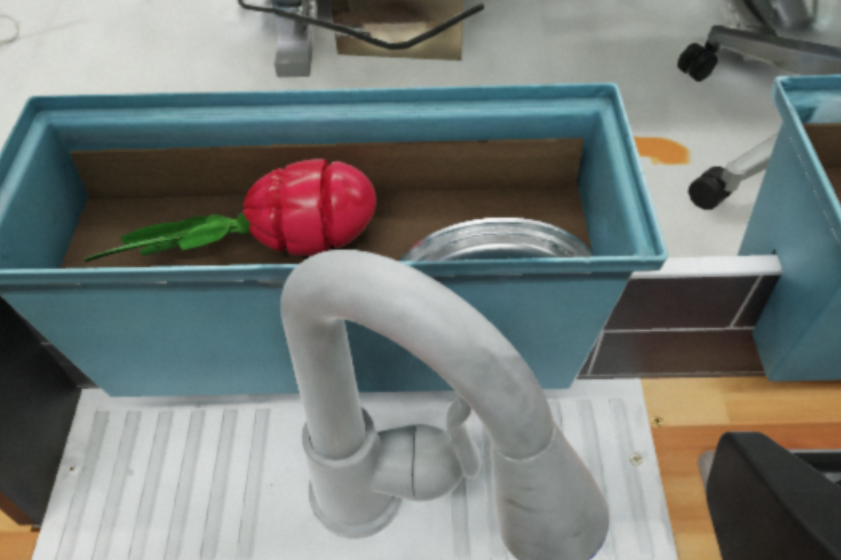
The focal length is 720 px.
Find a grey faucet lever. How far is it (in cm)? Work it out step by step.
Position in the image: (439, 450)
Edges: (414, 448), (477, 448)
Apparent size = 477 - 414 = 63 px
Physical size ≈ 2.9 cm
Distance from the camera = focal length · physical size / apparent size = 720 · 2.9 / 63 = 33.1 cm
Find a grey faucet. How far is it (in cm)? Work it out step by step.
Position in the image: (351, 492)
Edges: (311, 479), (413, 466)
Apparent size = √((413 - 311)² + (479 - 466)²) = 103 px
Physical size ≈ 4.8 cm
Distance from the camera = focal length · physical size / apparent size = 720 · 4.8 / 103 = 33.6 cm
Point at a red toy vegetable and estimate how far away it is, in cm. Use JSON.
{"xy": [276, 205], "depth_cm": 29.9}
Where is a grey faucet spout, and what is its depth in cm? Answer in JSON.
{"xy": [535, 498], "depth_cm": 21.1}
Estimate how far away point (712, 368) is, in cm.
40.9
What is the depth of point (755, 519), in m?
0.072
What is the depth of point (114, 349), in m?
0.319
